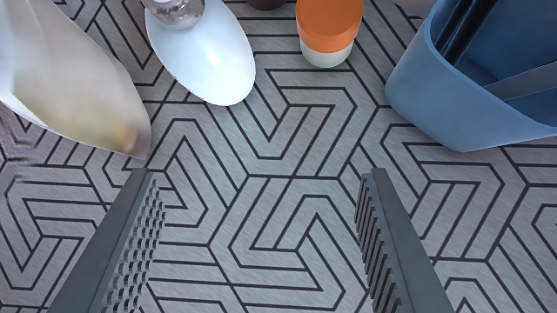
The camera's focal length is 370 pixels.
1. Estimate the camera's range to the point at (446, 243).
~24.3 centimetres
2. Teleop check — nudging the hand 5 centimetres forward, would it still be short of the white oval container at (209, 51)? Write 1 for yes and 0 for no.
1
3. How far left/right must the TCP travel to sit in line with the white oval container at (209, 51)?
left: 3.0 centimetres
